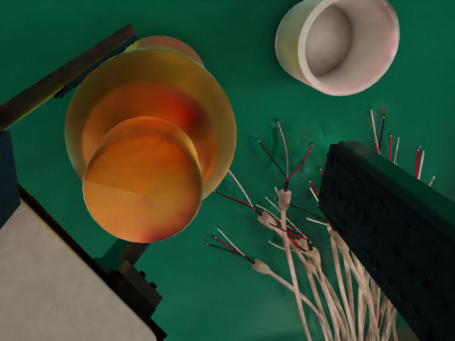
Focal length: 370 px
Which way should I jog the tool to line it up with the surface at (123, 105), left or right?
Left
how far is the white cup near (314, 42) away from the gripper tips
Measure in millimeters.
Approx. 236 mm
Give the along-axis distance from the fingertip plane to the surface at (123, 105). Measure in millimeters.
Approx. 37 mm
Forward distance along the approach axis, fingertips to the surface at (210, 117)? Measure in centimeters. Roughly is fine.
Approx. 4 cm
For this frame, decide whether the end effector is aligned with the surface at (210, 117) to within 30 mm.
Yes
